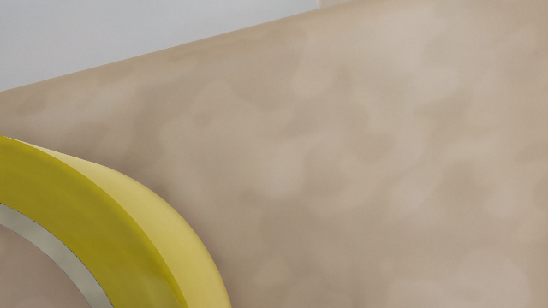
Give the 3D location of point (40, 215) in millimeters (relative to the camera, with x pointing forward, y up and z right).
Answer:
(87, -10, -38)

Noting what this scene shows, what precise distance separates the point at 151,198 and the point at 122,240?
3.4 cm

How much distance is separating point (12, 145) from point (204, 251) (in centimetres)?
5.2

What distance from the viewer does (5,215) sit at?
3.40 inches

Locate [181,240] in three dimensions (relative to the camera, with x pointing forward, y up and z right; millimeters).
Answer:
(108, -18, -19)

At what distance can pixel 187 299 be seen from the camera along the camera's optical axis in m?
0.087

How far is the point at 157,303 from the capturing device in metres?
0.084

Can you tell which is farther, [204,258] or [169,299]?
[204,258]

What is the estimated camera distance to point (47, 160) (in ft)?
0.288

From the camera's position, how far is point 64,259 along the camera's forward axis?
85 mm

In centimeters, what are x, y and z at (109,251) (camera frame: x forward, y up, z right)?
(8.6, -1.6, -2.7)

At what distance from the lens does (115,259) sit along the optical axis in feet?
0.280

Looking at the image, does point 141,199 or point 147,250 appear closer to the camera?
point 147,250

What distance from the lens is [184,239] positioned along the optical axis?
0.367 ft

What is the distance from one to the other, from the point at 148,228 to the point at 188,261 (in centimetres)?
1.5

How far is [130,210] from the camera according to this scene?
0.090m

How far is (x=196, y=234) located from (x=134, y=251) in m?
0.044

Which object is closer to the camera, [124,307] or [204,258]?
[124,307]

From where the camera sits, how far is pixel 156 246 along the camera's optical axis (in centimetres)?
8.7
